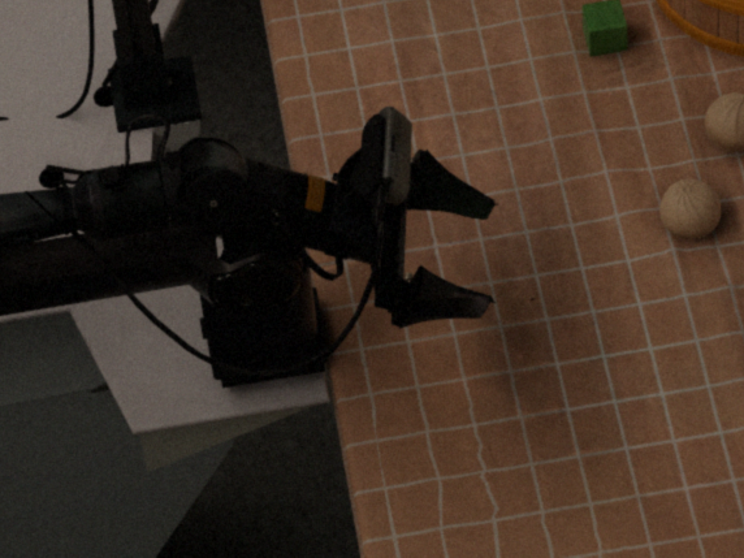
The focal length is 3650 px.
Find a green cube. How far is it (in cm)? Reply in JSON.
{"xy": [601, 40], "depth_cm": 320.8}
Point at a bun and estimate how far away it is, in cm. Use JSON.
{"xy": [697, 211], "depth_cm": 306.1}
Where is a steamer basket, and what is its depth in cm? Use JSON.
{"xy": [710, 21], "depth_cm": 320.1}
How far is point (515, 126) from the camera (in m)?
3.173
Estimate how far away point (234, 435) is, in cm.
303.8
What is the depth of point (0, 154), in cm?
320.4
